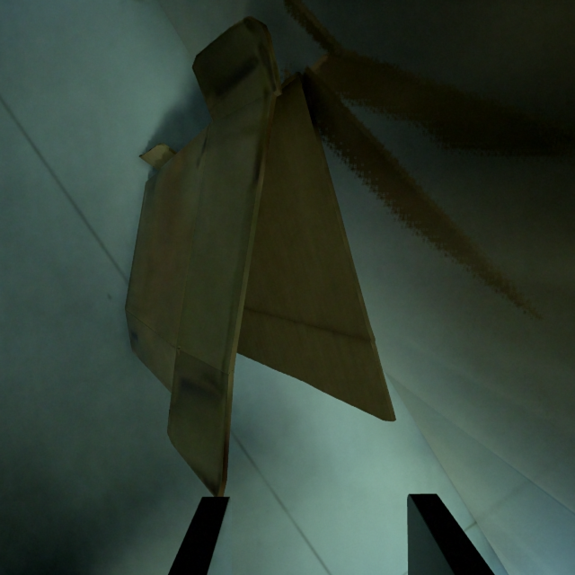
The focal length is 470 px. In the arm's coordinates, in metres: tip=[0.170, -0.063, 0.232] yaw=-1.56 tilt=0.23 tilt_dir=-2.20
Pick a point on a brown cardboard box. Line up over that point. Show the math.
Brown cardboard box: at (248, 225)
Spot straight below the gripper: (229, 309)
Gap right in the image ≈ -0.005 m (measured in the arm's xy plane; from this camera angle, the point appears right of the landing spot)
Gap up in the image ≈ 0.074 m
Image right, in the arm's axes = (cos(yaw), sin(yaw)) = (cos(-1.56), sin(-1.56)) = (0.011, -1.000)
Image up, in the arm's axes = (-sin(yaw), cos(yaw)) = (1.000, 0.011)
Move = gap right · image right + gap up · image up = -0.005 · (0.011, -1.000) + 0.074 · (1.000, 0.011) = (0.074, 0.006) m
New position = tip + move = (0.170, -0.063) + (0.074, 0.006) = (0.244, -0.057) m
Length of the move = √(0.074² + 0.006²) = 0.074 m
Lined up before moving (within 0.02 m)? 0.074 ≥ 0.02, so no
